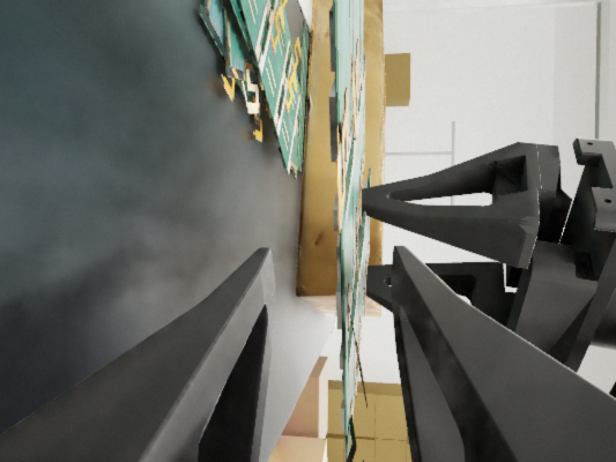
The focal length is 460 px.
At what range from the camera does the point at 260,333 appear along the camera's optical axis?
0.353 feet

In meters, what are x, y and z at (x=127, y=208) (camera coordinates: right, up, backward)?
(-0.062, 0.008, -0.161)

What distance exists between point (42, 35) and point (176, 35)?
0.084m

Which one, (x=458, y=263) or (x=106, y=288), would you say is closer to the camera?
(x=106, y=288)

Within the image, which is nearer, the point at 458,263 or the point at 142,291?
the point at 142,291

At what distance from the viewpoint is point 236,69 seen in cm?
25.4

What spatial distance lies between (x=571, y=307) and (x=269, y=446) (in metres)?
0.276

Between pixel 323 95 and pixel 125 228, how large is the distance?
1.257 feet

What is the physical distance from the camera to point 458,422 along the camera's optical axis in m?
0.063

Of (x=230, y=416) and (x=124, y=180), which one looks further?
(x=124, y=180)

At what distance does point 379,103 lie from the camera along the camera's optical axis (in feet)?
1.601

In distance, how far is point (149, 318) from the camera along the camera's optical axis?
0.177 meters

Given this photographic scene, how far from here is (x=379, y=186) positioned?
21.4 cm

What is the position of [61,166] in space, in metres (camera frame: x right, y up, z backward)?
(-0.068, 0.018, -0.129)

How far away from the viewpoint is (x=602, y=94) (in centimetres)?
146.7

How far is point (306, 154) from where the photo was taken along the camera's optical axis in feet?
1.614

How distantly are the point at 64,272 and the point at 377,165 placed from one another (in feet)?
1.234
